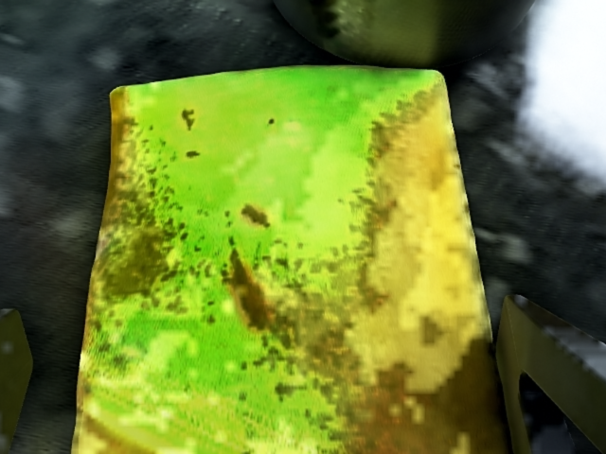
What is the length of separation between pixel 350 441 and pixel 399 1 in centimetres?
9.3

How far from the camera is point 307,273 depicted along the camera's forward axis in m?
0.130

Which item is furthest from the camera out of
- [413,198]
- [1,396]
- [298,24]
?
[298,24]

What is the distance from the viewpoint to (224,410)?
0.380 ft

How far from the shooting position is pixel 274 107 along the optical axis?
0.152m

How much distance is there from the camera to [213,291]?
0.423 ft

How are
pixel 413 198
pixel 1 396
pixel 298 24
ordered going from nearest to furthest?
pixel 1 396
pixel 413 198
pixel 298 24

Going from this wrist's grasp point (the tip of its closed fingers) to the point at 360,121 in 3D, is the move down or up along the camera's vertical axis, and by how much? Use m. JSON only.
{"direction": "up", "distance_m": 0.042}

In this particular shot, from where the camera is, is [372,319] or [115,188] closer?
[372,319]

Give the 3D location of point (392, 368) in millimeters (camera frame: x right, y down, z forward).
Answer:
(16, 26, 121)

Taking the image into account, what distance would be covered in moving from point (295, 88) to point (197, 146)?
0.026m

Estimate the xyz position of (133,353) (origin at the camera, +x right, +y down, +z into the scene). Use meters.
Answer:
(-0.030, 0.023, 0.123)

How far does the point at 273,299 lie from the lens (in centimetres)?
12.7

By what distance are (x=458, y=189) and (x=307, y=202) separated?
0.033 meters

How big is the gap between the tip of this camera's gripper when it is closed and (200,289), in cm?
1.4

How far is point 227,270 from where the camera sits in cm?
13.1

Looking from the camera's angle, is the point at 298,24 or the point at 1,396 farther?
the point at 298,24

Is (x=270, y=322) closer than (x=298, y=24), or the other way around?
(x=270, y=322)

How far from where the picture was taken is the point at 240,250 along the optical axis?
0.134 metres

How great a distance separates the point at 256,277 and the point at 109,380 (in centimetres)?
3.2

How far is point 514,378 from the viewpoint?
11.6cm

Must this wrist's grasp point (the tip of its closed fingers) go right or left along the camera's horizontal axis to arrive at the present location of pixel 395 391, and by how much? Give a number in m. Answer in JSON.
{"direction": "right", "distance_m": 0.024}

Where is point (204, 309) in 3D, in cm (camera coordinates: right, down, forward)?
(-1.8, 1.5, 12.7)

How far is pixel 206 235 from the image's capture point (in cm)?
13.7

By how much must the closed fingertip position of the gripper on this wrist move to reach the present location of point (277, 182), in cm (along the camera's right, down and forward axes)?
(0.2, -2.9, 1.3)

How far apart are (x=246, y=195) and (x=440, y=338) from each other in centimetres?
4.9

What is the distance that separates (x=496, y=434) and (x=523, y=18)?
0.113 meters
